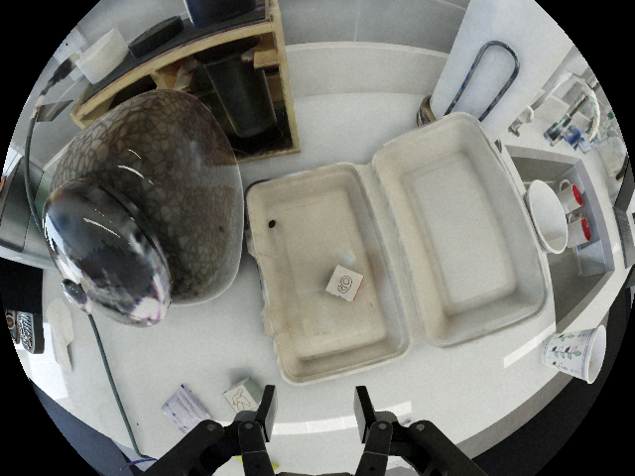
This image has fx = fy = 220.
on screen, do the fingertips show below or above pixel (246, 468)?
above
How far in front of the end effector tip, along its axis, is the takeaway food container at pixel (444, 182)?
11.7 cm
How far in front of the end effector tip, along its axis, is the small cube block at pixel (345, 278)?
9.4 cm
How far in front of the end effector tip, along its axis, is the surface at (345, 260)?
12.8 cm
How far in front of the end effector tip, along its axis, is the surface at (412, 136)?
10.6 cm
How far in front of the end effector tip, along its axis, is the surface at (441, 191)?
11.9 cm
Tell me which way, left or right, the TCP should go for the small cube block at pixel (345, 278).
right
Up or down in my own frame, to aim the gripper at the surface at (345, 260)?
up
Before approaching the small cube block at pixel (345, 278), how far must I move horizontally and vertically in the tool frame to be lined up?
right by 3.0 cm, up by 6.7 cm
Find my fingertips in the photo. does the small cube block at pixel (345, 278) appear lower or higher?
higher
